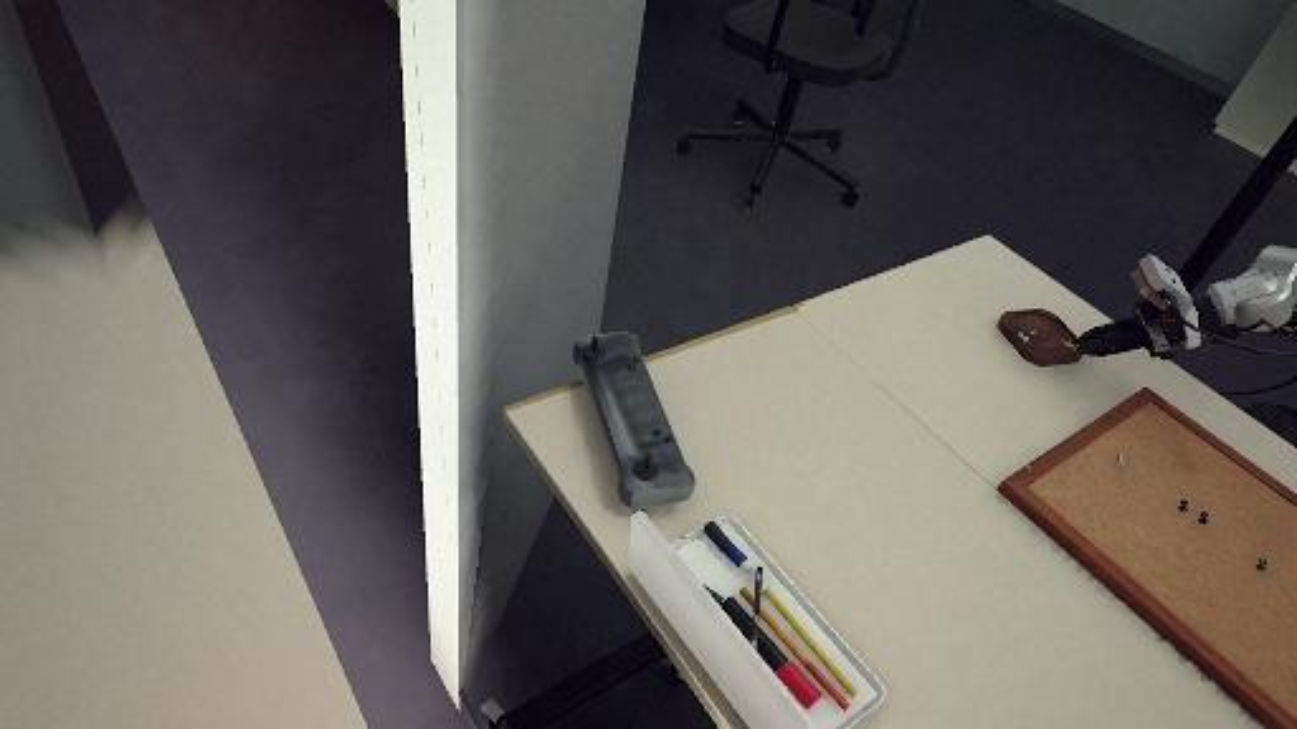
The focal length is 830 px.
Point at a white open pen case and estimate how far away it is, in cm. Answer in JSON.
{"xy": [728, 659], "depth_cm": 58.6}
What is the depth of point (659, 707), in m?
1.420
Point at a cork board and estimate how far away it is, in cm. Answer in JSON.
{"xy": [1143, 542], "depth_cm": 81.0}
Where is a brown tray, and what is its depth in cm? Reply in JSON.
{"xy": [1050, 355], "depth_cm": 100.7}
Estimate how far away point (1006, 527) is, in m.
0.814
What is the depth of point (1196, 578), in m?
0.789
